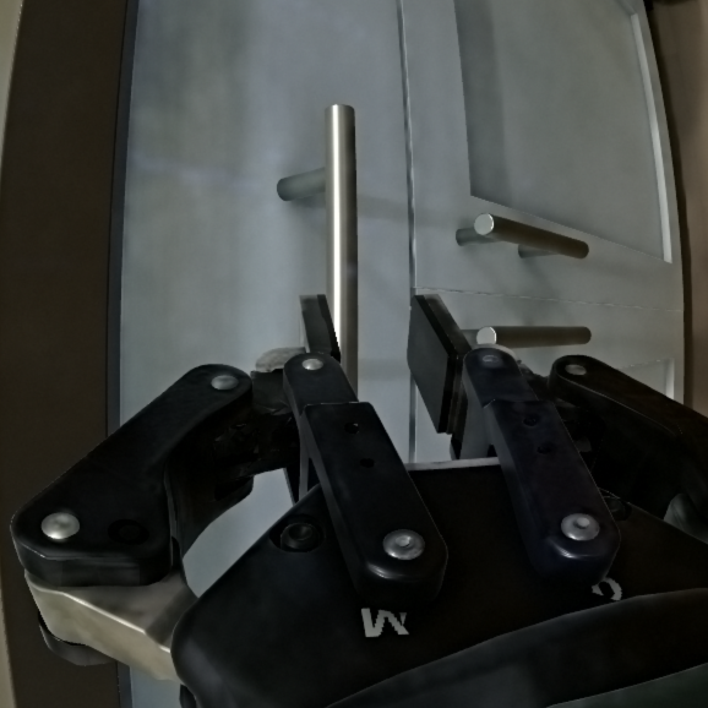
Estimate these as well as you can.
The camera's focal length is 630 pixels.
Comparing the point at 583,581 with the point at 467,25, the object at greater depth is the point at 467,25.
The camera is separated from the point at 218,444 by 12 cm.
The distance between the camera and the point at 385,210 comes out to 30 cm.
The estimated depth of the point at 191,578 from the camera is 22 cm.
Looking through the camera, the point at 451,243 is about 34 cm away.
The direct distance between the point at 385,210 and the point at 218,444 works out to 20 cm.
The z-distance from the camera to the point at 524,495 is 9 cm.
